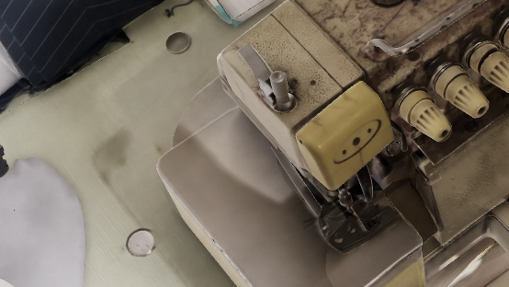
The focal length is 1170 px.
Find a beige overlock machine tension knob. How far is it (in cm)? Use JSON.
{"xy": [459, 95], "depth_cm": 79.4}
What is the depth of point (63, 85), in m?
1.098
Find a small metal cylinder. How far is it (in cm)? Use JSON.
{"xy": [279, 80], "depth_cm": 76.6}
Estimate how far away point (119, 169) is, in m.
1.042
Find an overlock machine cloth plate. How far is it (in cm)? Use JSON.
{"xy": [385, 254], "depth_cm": 84.9}
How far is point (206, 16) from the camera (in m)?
1.101
